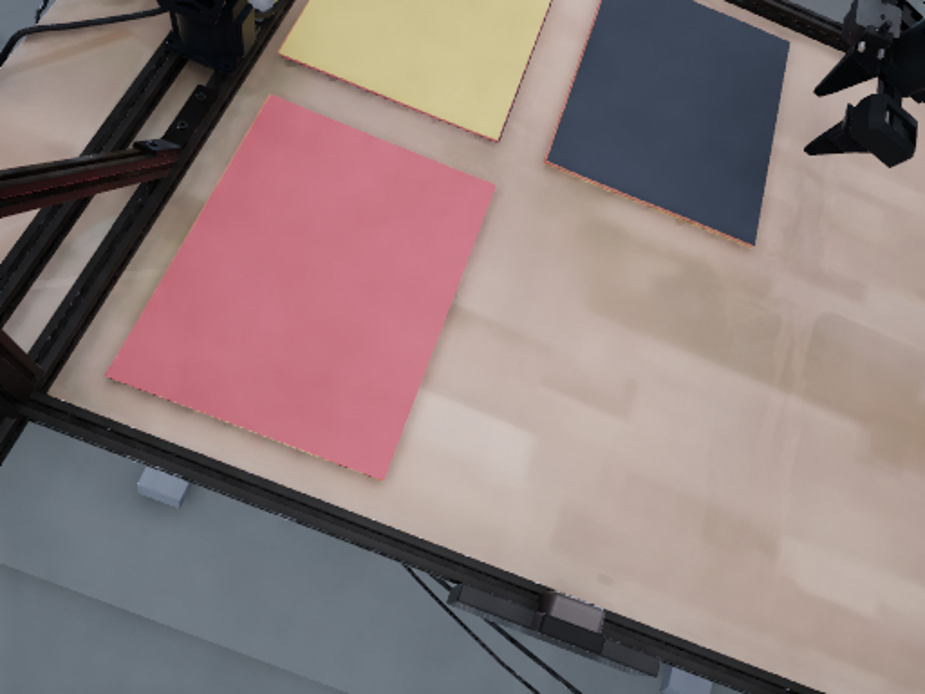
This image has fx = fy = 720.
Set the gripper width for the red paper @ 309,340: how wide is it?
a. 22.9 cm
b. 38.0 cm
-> a
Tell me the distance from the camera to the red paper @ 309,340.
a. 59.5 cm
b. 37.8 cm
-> a
